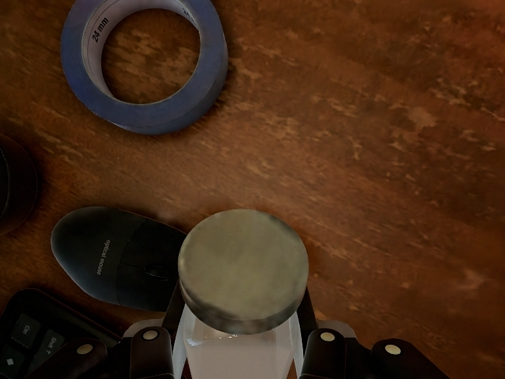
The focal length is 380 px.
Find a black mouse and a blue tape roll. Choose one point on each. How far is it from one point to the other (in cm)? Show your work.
Black mouse: pixel (112, 242), depth ≈ 24.6 cm
Blue tape roll: pixel (85, 75), depth ≈ 25.4 cm
Offset in the image plane ≈ 11.1 cm
Depth offset = 25.4 − 24.6 = 0.8 cm
Total distance = √(offset in the image plane² + depth offset²) = √(11.1² + 0.8²) = 11.1 cm
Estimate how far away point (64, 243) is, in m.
0.250
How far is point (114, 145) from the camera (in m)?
0.280
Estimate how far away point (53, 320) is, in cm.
26.2
